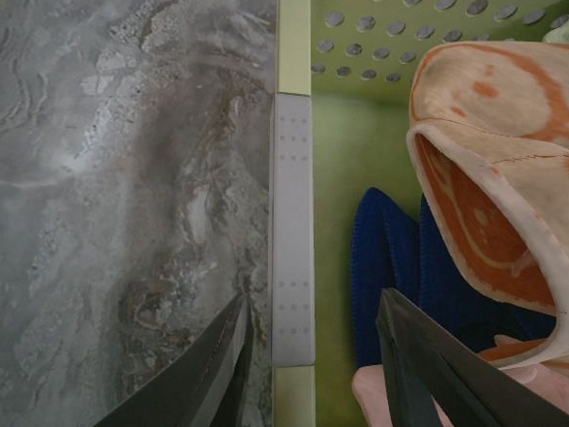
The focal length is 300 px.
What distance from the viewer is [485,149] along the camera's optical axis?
0.08 meters

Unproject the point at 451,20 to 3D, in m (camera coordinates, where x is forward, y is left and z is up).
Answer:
(0.136, -0.076, 0.087)

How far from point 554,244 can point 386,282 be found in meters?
0.10

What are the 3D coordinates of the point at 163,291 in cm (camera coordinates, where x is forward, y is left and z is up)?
(15.4, 6.0, -4.0)

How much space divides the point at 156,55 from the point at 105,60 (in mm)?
27

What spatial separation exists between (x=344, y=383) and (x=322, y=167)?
11.9 cm

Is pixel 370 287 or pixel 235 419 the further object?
pixel 370 287

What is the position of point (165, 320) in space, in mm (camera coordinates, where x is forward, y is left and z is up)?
(151, 58, -53)

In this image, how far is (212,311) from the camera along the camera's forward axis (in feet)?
0.51

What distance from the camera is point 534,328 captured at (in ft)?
0.44

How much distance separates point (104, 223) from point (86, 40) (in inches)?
4.14

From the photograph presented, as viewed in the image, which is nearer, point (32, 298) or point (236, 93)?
point (32, 298)

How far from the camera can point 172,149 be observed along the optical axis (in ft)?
0.56

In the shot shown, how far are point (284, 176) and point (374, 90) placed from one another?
12.7cm

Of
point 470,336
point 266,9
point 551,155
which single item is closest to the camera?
point 551,155

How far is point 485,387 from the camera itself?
1.85 inches

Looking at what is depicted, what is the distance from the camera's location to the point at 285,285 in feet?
0.27

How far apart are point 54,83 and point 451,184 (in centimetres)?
20.2

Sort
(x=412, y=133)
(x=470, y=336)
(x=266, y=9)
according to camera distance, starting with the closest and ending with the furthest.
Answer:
(x=412, y=133) → (x=470, y=336) → (x=266, y=9)

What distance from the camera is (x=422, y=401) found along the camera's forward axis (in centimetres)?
7.3

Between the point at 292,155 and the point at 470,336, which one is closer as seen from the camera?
the point at 292,155

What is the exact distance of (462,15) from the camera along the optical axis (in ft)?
0.44

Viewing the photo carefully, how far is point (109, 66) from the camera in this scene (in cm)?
17.5
